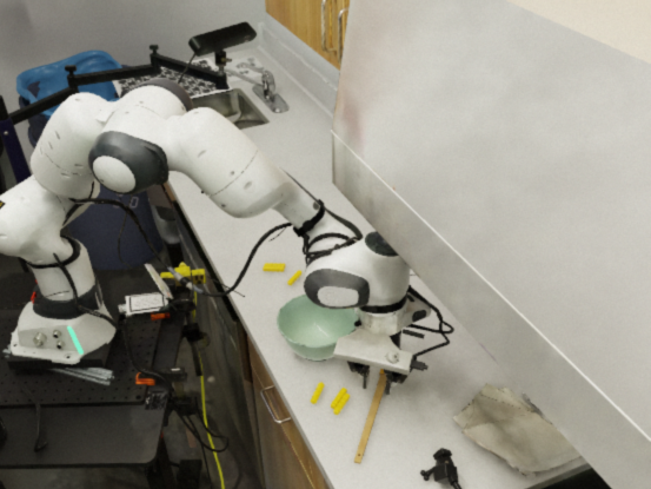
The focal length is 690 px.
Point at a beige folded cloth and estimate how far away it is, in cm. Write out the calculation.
Location: (525, 428)
Endpoints: (473, 399), (552, 467)
Size in the image = √((552 − 473)² + (467 − 399)²) = 104 px
True size ≈ 18.4 cm
Distance = focal length × true size / size in the image = 690 × 18.4 / 104 = 122.1 cm
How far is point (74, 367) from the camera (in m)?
1.455
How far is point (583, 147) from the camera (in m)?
0.503
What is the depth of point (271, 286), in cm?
164.8
